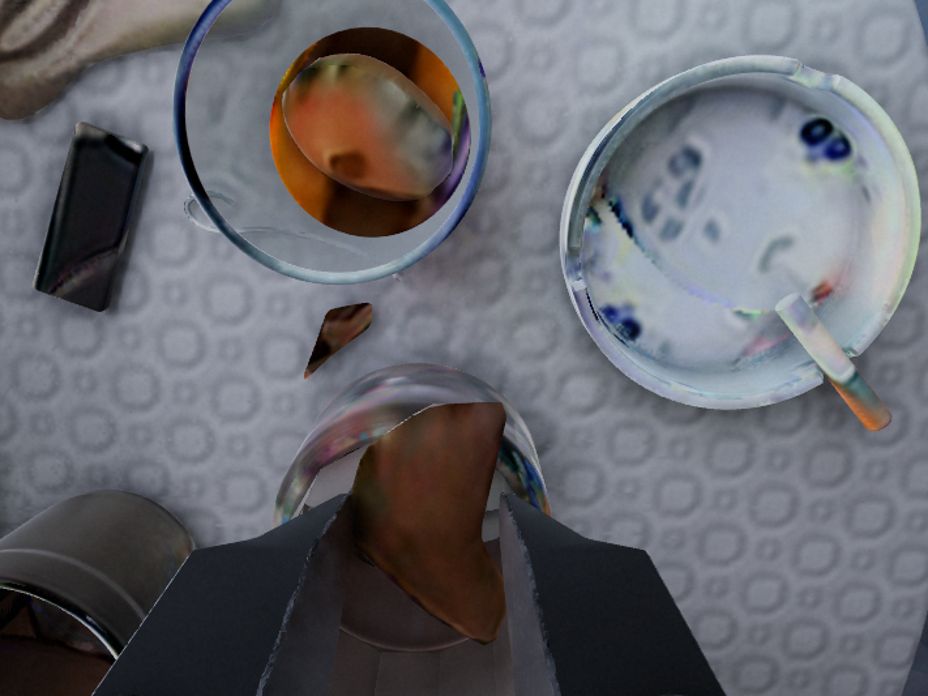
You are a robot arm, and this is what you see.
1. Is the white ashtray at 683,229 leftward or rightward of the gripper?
Right for the white ashtray at 683,229.
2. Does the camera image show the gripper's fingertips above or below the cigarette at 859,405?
The gripper's fingertips appear below the cigarette at 859,405 in the camera image.
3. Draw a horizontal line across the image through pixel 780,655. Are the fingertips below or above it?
In the image, the fingertips are above pixel 780,655.
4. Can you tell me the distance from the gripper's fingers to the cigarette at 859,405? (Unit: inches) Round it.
6 inches, roughly.
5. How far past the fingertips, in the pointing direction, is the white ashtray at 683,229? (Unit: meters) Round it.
0.12 meters or so.
